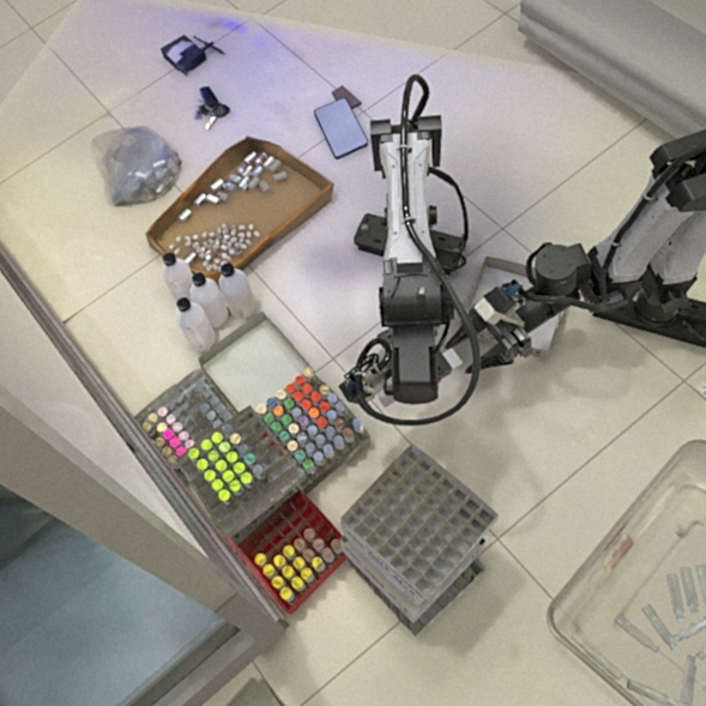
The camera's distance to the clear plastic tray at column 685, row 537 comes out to 1.21 meters.
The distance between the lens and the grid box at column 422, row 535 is 1.06 meters.
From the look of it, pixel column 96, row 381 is 1.23 meters from the camera.
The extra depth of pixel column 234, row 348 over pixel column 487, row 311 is 0.28 meters.
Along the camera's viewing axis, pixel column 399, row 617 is 1.18 meters out.
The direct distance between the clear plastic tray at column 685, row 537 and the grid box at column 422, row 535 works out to 0.42 meters.
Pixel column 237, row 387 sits 1.37 meters from the camera.
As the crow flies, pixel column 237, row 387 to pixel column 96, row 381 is 0.25 meters.
